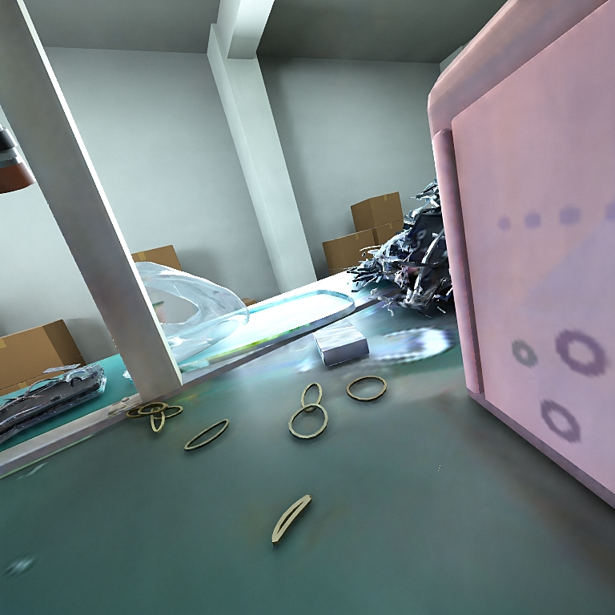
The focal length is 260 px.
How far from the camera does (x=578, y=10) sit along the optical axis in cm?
6.7

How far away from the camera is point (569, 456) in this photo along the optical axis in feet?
0.344

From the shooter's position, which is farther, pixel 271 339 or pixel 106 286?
pixel 271 339

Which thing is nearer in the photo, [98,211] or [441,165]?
[441,165]

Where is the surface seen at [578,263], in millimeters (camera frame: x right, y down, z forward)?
(84, -14, 81)

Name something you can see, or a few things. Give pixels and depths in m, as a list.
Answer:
- pale upright post (59,149): 0.228 m
- rubber bands (180,407): 0.257 m

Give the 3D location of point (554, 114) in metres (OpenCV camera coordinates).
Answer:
(0.072, -0.056, 0.076)

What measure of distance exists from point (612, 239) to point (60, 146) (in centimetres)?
35.9

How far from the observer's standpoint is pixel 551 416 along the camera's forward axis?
10.8 centimetres

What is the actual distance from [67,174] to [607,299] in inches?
14.09

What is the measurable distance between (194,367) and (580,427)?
33.8cm

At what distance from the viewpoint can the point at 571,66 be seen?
6.9cm

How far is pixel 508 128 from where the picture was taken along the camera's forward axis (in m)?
0.091

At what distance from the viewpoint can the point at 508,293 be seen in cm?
11.1

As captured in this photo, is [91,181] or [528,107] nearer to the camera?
[528,107]

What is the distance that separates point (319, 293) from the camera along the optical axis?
1.854 feet

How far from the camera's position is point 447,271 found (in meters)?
0.327

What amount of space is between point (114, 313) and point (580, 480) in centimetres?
34.4
